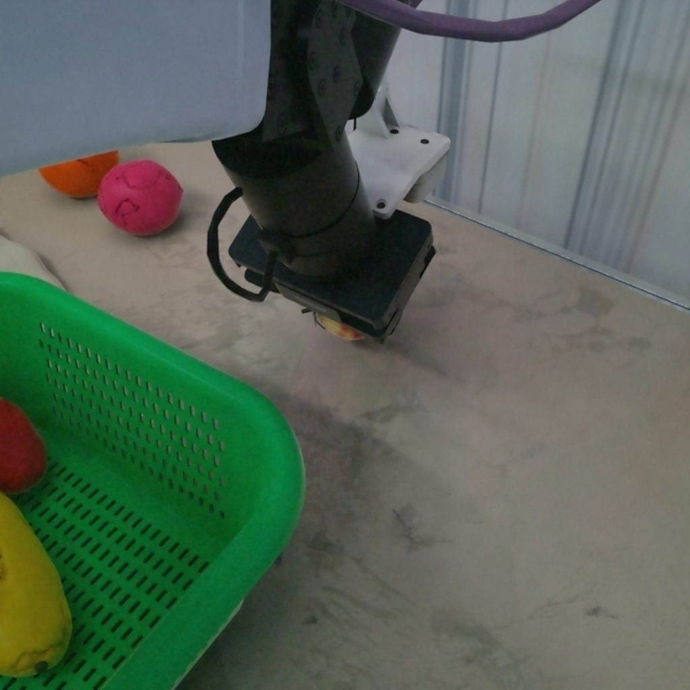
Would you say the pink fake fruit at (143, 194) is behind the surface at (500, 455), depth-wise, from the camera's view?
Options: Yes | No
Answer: Yes
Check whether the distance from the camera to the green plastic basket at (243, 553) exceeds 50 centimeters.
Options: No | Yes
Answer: No
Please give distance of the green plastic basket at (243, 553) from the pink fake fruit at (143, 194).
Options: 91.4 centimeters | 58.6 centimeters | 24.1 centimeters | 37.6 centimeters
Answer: 37.6 centimeters
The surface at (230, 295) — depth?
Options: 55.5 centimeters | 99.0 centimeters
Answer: 55.5 centimeters
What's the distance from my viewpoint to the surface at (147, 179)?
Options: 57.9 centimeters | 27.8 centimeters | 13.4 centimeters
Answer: 57.9 centimeters
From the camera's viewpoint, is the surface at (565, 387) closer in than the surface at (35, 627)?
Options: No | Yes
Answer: No
